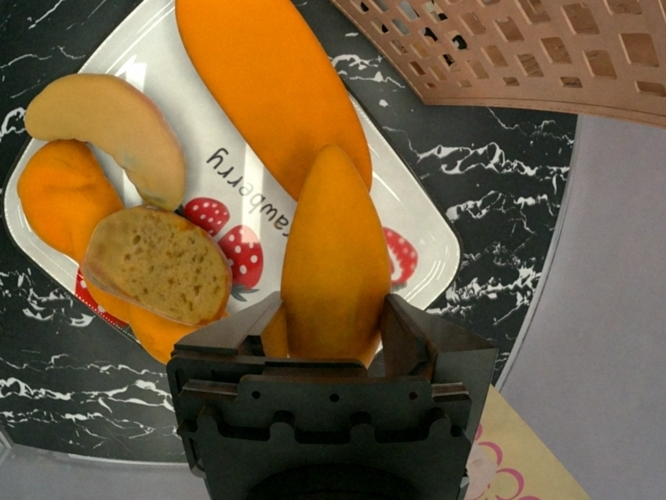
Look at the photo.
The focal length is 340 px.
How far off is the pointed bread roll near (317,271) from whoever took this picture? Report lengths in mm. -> about 140 mm
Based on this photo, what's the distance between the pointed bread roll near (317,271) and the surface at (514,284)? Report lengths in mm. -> about 324 mm
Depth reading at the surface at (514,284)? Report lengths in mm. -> about 368 mm
